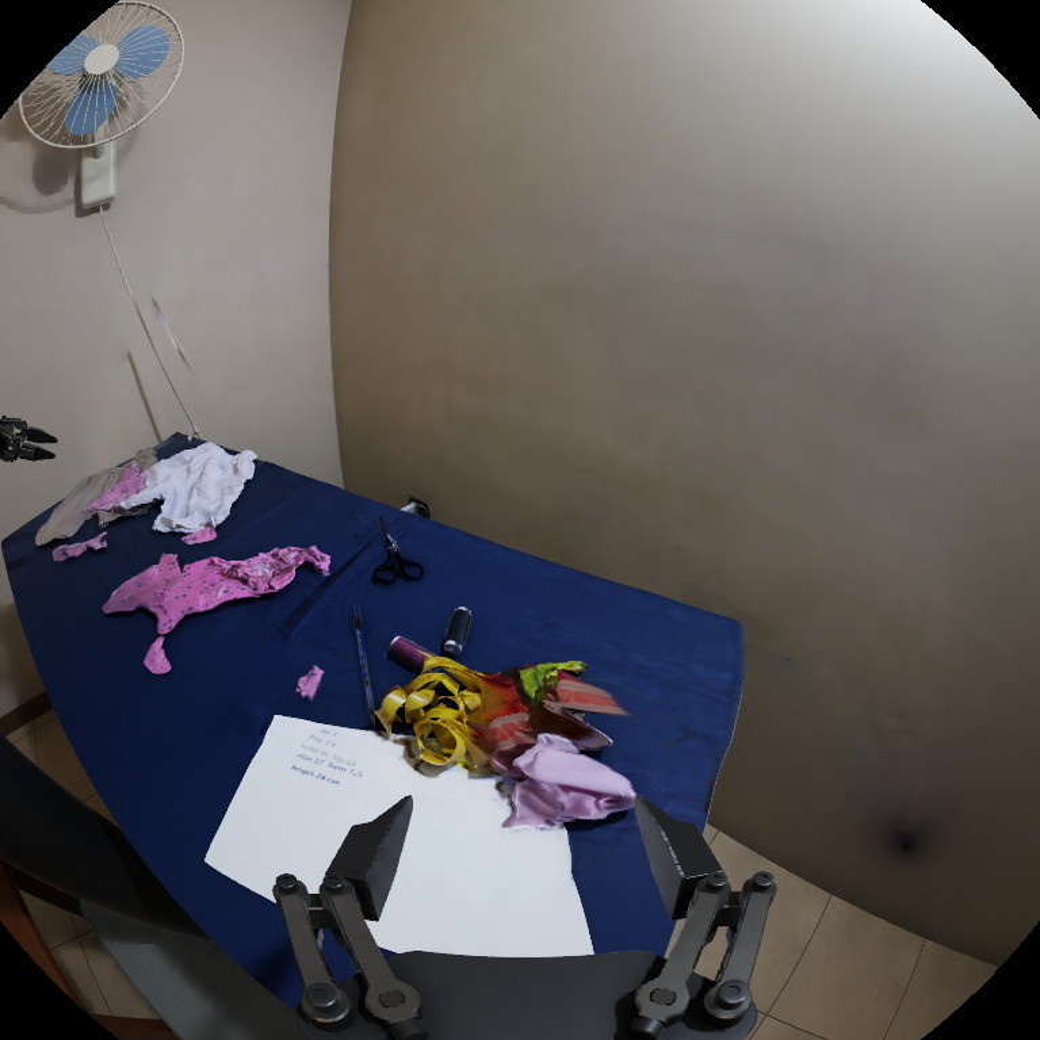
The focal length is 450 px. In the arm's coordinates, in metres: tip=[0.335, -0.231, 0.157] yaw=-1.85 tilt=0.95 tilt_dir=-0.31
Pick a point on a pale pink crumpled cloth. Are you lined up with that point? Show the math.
Pale pink crumpled cloth: at (543, 799)
Spot straight below the gripper: (510, 878)
Gap right in the picture ≈ 0.026 m
Gap up in the picture ≈ 0.066 m
Picture right, in the arm's axes = (cos(yaw), sin(yaw)) = (cos(-1.85), sin(-1.85)) = (-0.276, -0.961)
Picture up, in the arm's axes = (-sin(yaw), cos(yaw)) = (0.961, -0.276)
Move = gap right · picture right + gap up · picture up = 0.026 · (-0.276, -0.961) + 0.066 · (0.961, -0.276) = (0.056, -0.043) m
New position = tip + move = (0.335, -0.231) + (0.056, -0.043) = (0.391, -0.274) m
Length of the move = √(0.056² + (-0.043)²) = 0.071 m
Lined up (within 0.02 m)? 0.071 ≥ 0.02, so no
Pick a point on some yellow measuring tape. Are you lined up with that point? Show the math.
Yellow measuring tape: at (467, 699)
Spot straight below the gripper: (510, 878)
Gap right in the picture ≈ -0.041 m
Gap up in the picture ≈ 0.160 m
Picture right, in the arm's axes = (cos(yaw), sin(yaw)) = (cos(-1.85), sin(-1.85)) = (-0.276, -0.961)
Picture up, in the arm's axes = (-sin(yaw), cos(yaw)) = (0.961, -0.276)
Move = gap right · picture right + gap up · picture up = -0.041 · (-0.276, -0.961) + 0.160 · (0.961, -0.276) = (0.165, -0.005) m
New position = tip + move = (0.335, -0.231) + (0.165, -0.005) = (0.500, -0.236) m
Length of the move = √(0.165² + (-0.005)²) = 0.165 m
Lined up (within 0.02 m)? 0.165 ≥ 0.02, so no
